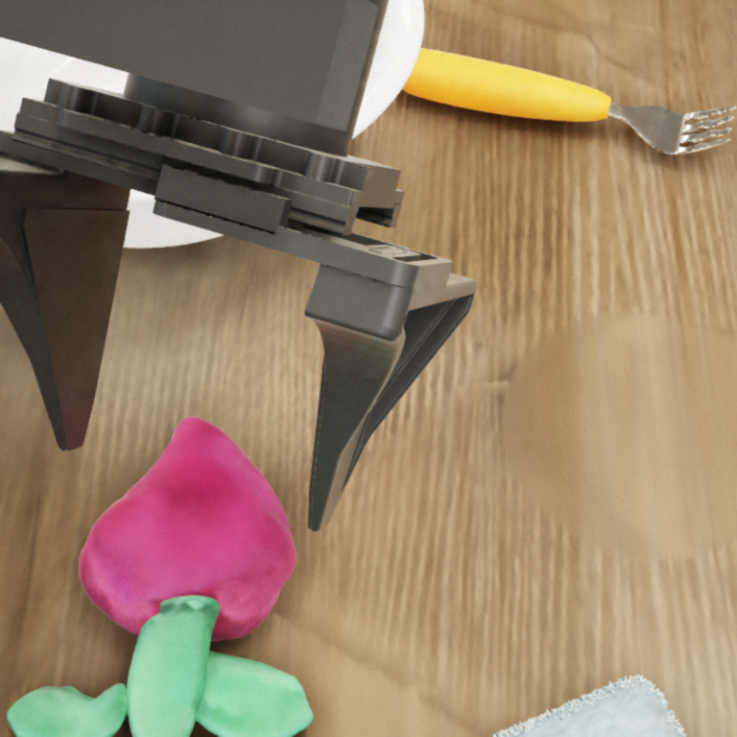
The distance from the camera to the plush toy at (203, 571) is 19.1 inches.
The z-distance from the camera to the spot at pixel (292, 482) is 21.7 inches.
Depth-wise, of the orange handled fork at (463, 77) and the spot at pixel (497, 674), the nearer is the spot at pixel (497, 674).
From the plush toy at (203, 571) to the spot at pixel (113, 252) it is 3.8 inches.
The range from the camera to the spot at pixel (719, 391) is 23.0 inches.
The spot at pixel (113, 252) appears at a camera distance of 18.2 inches.
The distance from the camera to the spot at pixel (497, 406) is 22.7 inches.
